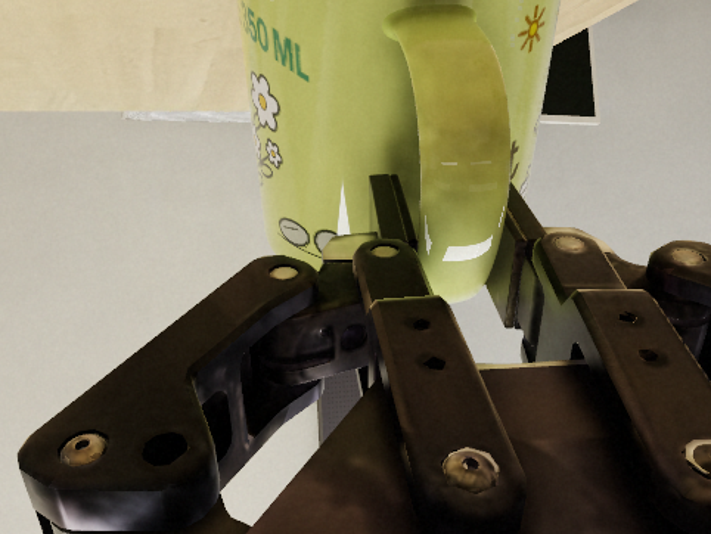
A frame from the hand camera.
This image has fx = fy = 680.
The surface at <3, 419> — depth? Round it. 143 cm.
Report the depth value at the surface at <505, 400>. Round it. Its depth is about 9 cm.
Depth to the surface at <98, 375>, please. Round it. It's 150 cm away.
Does the surface at <313, 183> or the surface at <73, 345> sit farther from the camera? The surface at <73, 345> is farther.
the depth at the surface at <378, 319>? Round it. It's 10 cm away.
Checking: how far is the surface at <313, 183> from the surface at <98, 375>? Round it. 146 cm
